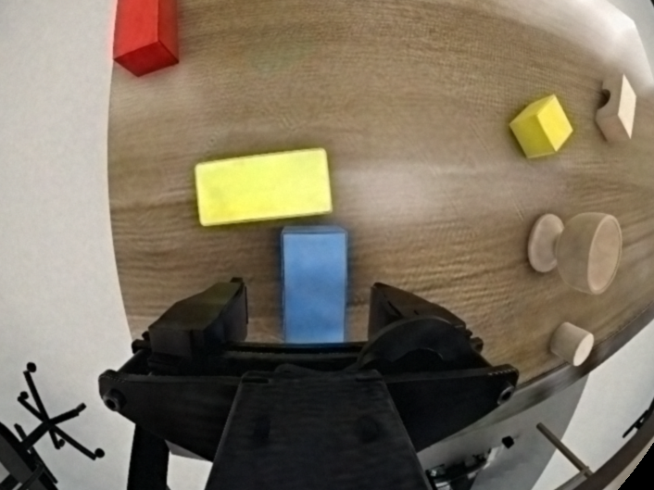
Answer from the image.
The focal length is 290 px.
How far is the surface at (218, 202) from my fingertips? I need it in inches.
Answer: roughly 2.4 inches
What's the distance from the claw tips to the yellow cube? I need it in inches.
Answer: 6.9 inches from the fingertips.
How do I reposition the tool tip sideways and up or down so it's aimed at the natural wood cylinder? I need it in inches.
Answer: Approximately 8.2 inches right and 2.7 inches down.
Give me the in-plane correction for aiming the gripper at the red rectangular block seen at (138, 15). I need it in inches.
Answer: Approximately 3.8 inches left and 5.9 inches up.
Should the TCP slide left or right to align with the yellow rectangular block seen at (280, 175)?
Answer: I'd say left.
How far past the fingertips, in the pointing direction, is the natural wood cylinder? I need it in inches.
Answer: About 0.6 inches, forward only.
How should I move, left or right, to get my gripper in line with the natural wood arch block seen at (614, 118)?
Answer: Should be right.
